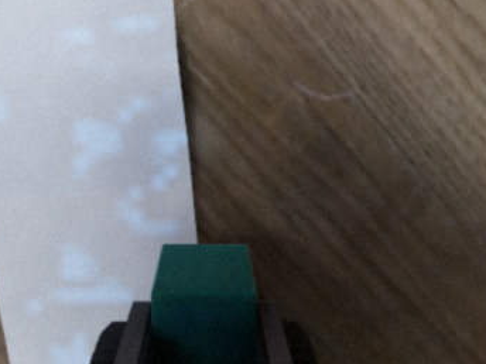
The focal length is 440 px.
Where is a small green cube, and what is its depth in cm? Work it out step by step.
Pixel: (197, 292)
Edges: (151, 313), (255, 313)
Span in the image = 255 - 151 = 104 px
Actual span ~ 2.6 cm
Depth = focal length * actual span / span in the image = 440 * 2.6 / 104 = 11.0 cm
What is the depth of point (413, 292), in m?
0.168
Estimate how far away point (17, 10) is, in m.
0.149
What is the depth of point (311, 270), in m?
0.167
